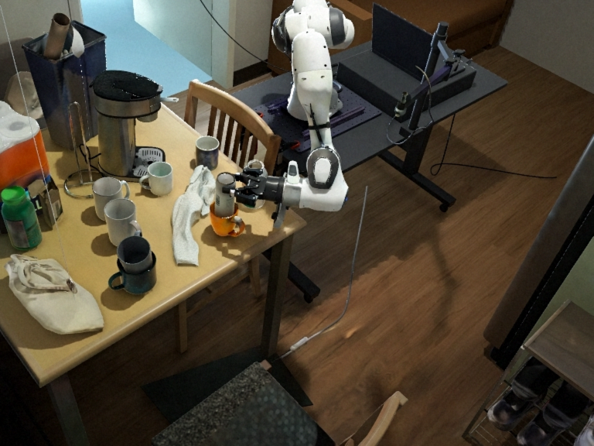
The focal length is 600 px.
The distance of the coffee maker at column 109, row 89 from the chair at column 268, row 137 is about 1.8 feet.
The range from the camera to the small cardboard box at column 48, row 213 is 5.7 feet.
The distance between the lens and the coffee maker at column 109, row 89 is 5.8 feet.
From the camera's viewpoint, the closer of the chair at column 268, row 137 and pixel column 61, row 346 is pixel column 61, row 346.
The camera sees pixel column 568, row 305 at a depth of 6.6 feet.
Depth-wise, pixel column 489, row 93 exceeds pixel column 304, row 139 by 1.4 feet.
The actual distance between the small cardboard box at column 48, row 213 and the orange mug at column 216, row 224 is close to 1.6 feet.
From the lens, the orange mug at column 216, row 224 is about 5.9 feet away.
